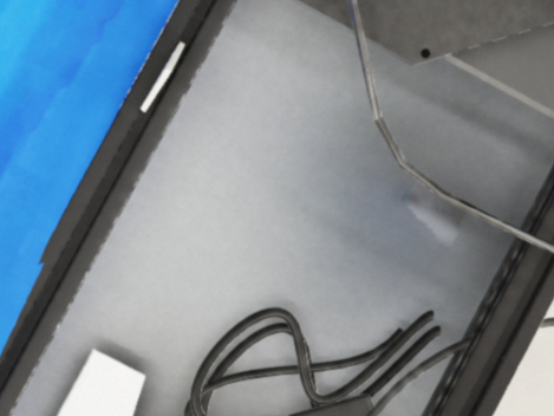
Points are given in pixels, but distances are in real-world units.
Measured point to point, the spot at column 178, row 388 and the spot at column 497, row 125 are 17.4cm apart.
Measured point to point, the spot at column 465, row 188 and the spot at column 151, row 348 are 14.8cm apart.
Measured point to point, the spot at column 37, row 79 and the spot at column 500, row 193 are 20.1cm apart.
